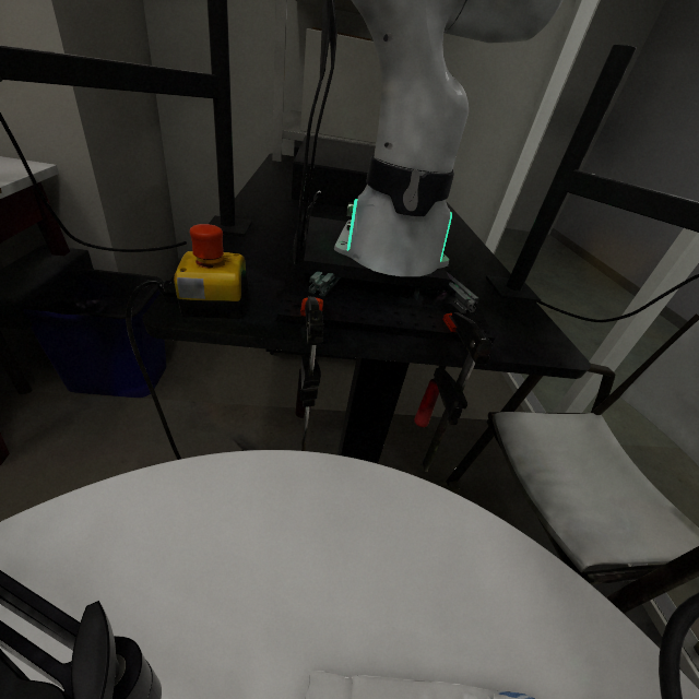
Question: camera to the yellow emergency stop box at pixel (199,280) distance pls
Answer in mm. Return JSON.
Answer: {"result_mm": 442}

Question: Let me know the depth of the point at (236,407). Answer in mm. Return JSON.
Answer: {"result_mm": 1460}

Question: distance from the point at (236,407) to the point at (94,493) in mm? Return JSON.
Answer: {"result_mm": 1059}

